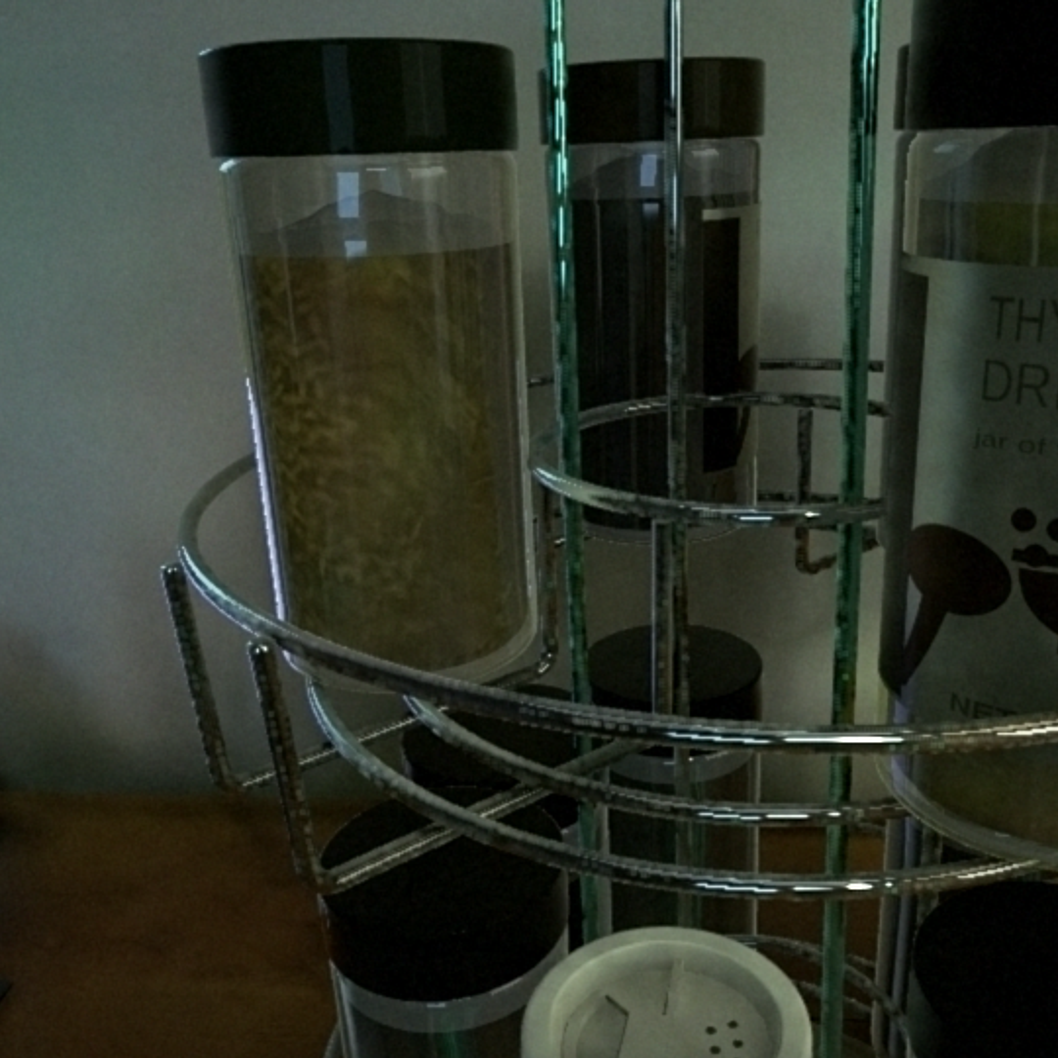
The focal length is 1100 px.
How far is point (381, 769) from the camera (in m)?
0.147
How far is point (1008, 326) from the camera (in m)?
0.105
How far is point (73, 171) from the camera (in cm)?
33.2
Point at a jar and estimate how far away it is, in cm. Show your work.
Location: (428, 575)
Edges: (250, 424), (526, 411)
Apparent size = √((526 − 250)² + (424 − 411)²) = 276 px
True size ≈ 4.1 cm
Depth = focal length × true size / apparent size = 1100 × 4.1 / 276 = 16.3 cm
